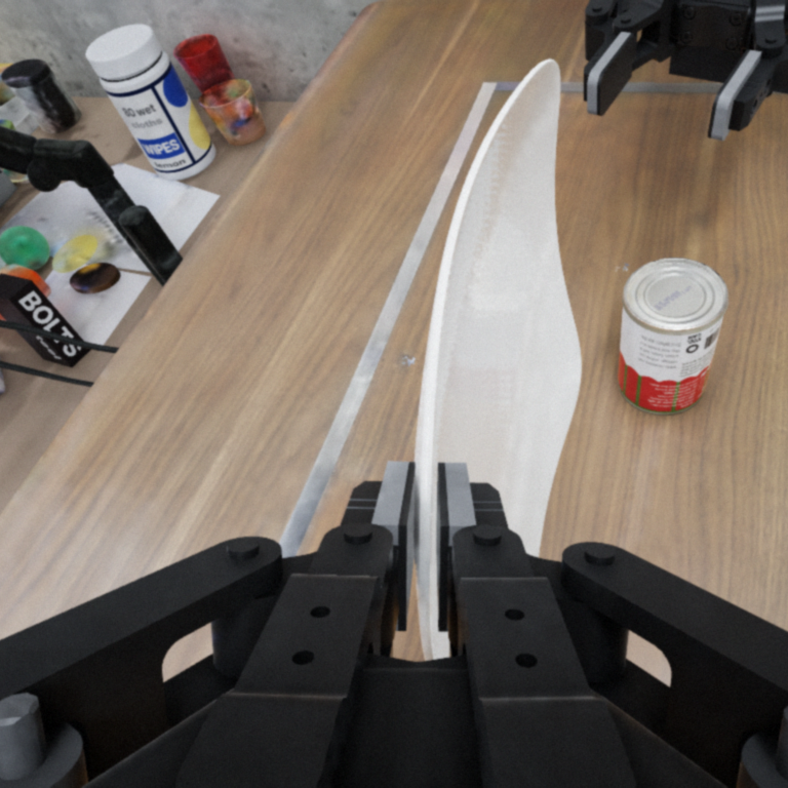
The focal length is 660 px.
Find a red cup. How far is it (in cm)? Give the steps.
Pixel: (199, 52)
Endpoints: (185, 70), (223, 53)
Apparent size = √((223 − 185)² + (70 − 53)²) = 42 px
Real size ≈ 7.1 cm
Depth = focal length × real size / apparent size = 660 × 7.1 / 42 = 111.6 cm
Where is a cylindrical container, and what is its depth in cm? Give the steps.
Pixel: (55, 101)
Endpoints: (25, 108), (59, 81)
Apparent size = √((59 − 25)² + (108 − 81)²) = 43 px
Real size ≈ 8.2 cm
Depth = focal length × real size / apparent size = 660 × 8.2 / 43 = 125.9 cm
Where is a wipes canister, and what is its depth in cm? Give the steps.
Pixel: (144, 81)
Endpoints: (123, 119), (183, 86)
Apparent size = √((183 − 123)² + (119 − 86)²) = 68 px
Real size ≈ 10.7 cm
Depth = focal length × real size / apparent size = 660 × 10.7 / 68 = 103.9 cm
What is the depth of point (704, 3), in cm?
32.0
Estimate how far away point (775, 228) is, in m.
0.59
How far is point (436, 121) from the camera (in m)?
0.78
